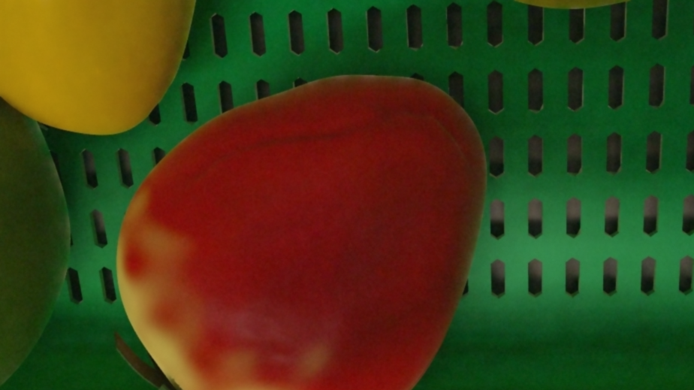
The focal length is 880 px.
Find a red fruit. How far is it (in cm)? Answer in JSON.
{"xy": [317, 222], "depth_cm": 11.9}
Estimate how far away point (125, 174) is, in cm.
17.2
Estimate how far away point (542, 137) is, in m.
0.157
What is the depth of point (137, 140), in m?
0.164
